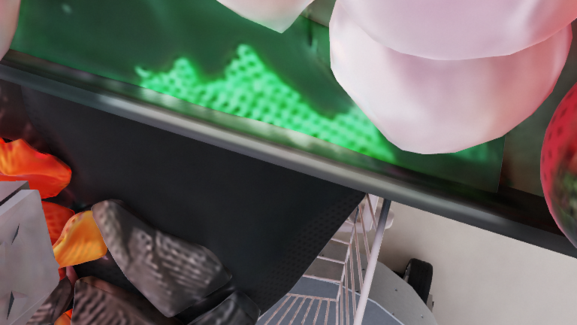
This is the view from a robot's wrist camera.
Q: How long would a straight line from the shopping cart at (370, 218) to pixel (53, 120) be? Don't use digits.
A: Twenty-seven inches.
Q: How far is pixel (53, 120) from me, looking through this camera? Don't use digits.
A: Nineteen inches.
Q: So how far away from us is the loose dark foam net at (193, 276) in this picture? Don't use digits.
A: Twenty inches.
Q: How far is the shopping cart at (370, 218) beyond pixel (264, 233) as seen from the camera? Don't use digits.
A: Twenty-one inches.
Q: What distance is pixel (229, 157) from the camera at? Don't use digits.
A: Nineteen inches.
